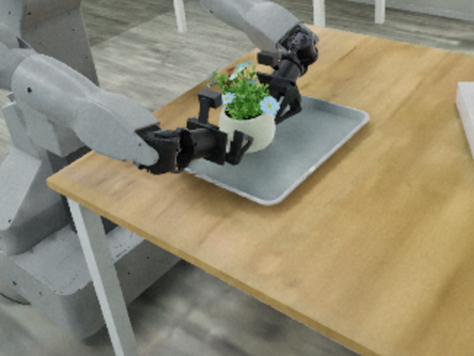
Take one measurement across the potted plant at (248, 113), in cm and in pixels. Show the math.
Real size ~ 18.0 cm
Opposite edges: (231, 68), (261, 148)
Size in pixels = sqrt((261 - 231)**2 + (148 - 68)**2) = 85 px
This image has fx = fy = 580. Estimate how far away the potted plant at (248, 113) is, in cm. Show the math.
Distance = focal length * real size / size in pixels = 580 * 18.0 / 85 = 122.8 cm
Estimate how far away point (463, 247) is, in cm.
97.6
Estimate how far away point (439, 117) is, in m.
1.335
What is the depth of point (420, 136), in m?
1.274
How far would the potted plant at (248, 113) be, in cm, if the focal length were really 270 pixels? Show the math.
Distance = focal length * real size / size in pixels = 270 * 18.0 / 85 = 57.2 cm
